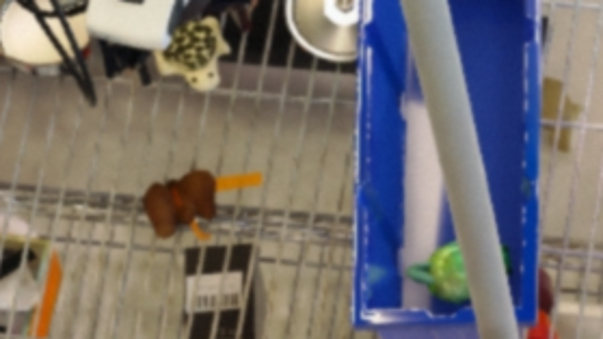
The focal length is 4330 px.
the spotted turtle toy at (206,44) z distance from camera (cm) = 341
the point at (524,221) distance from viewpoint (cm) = 319
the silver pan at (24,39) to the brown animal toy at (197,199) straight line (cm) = 21
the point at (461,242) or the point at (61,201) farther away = point at (61,201)
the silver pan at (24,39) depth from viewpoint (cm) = 346
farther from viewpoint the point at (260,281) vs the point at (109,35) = point at (260,281)
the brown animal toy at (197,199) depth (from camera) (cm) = 337
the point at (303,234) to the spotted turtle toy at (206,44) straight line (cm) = 62
